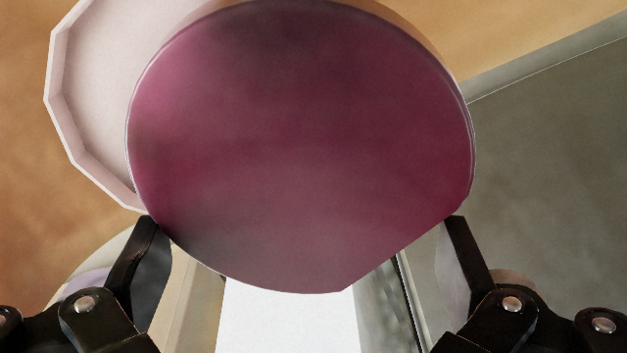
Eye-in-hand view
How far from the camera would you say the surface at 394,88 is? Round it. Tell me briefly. About 5 inches from the camera.
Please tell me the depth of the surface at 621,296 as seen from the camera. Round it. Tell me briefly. About 18 inches from the camera.
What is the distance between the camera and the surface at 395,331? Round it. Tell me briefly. Estimated at 35 inches.
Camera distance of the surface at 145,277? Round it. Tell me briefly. About 6 inches.
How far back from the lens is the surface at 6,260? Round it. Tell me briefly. I'd estimate 10 inches.
